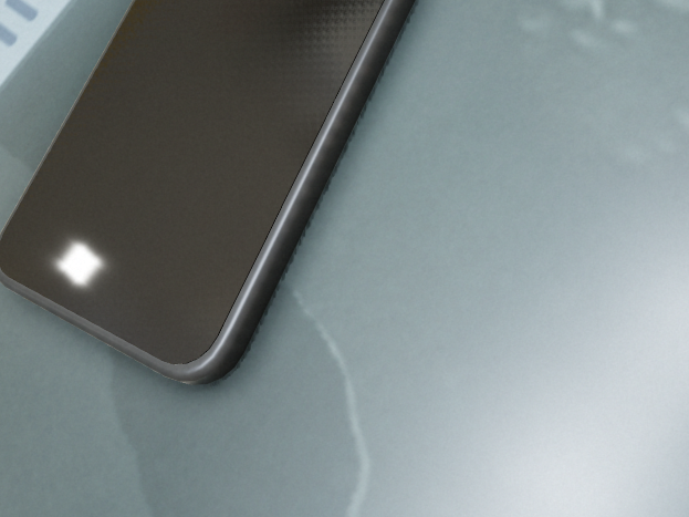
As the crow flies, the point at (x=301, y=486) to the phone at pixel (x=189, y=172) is 7.7 cm.
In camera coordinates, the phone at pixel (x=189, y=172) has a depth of 15.5 cm.
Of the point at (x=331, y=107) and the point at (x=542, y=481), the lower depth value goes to the point at (x=542, y=481).
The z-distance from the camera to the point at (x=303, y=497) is 12.9 cm.
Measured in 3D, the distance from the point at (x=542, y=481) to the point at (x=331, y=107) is 8.9 cm.
